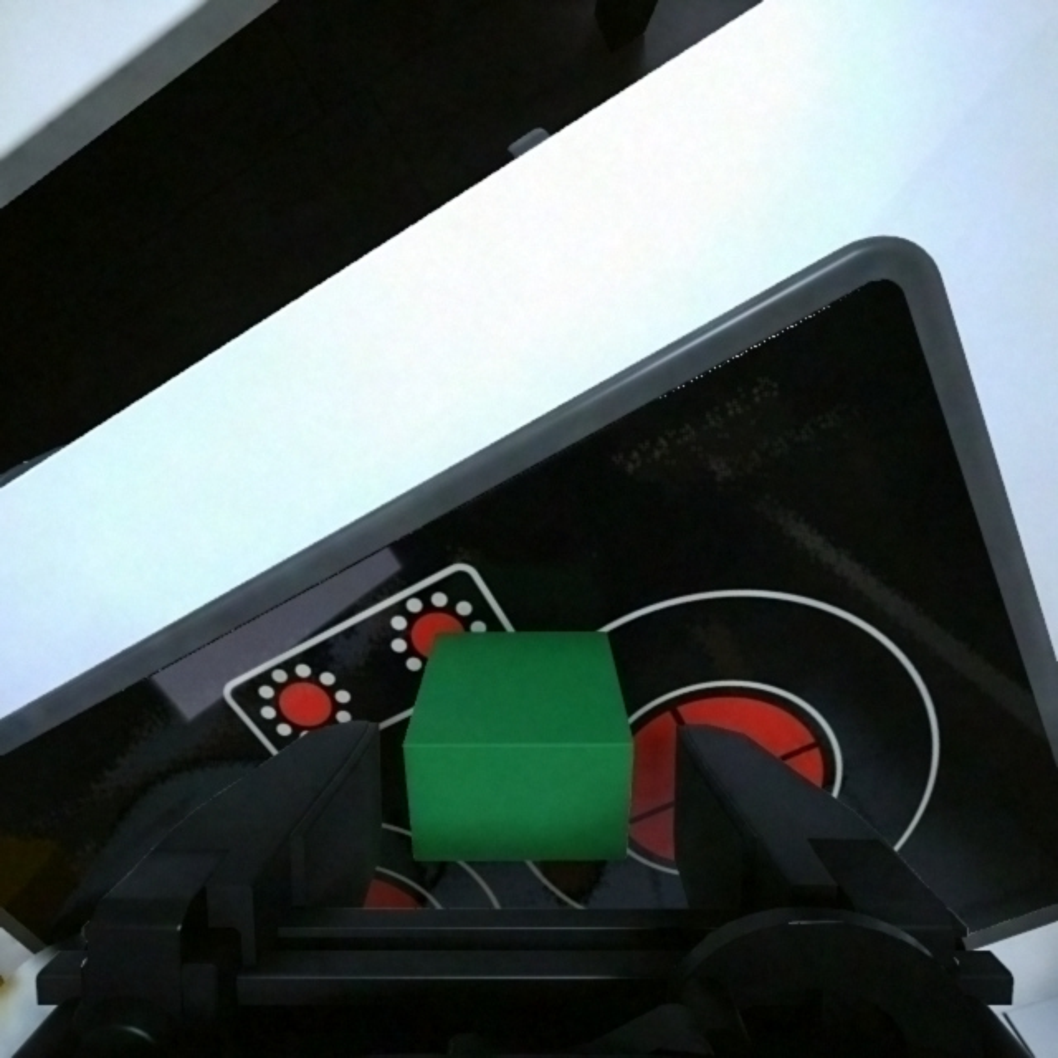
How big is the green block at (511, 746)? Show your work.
Actual size ≈ 3.8 cm
Endpoints: (403, 746), (634, 746)
Apparent size = 634 - 403 = 231 px
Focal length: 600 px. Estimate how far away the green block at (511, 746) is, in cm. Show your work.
Distance from the camera = focal length × actual size / apparent size = 600 × 3.8 / 231 = 9.9 cm
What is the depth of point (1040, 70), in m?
0.102
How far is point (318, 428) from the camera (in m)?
0.123
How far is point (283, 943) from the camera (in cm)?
6.8
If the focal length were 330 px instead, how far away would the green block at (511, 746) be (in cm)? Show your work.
Distance from the camera = focal length × actual size / apparent size = 330 × 3.8 / 231 = 5.4 cm
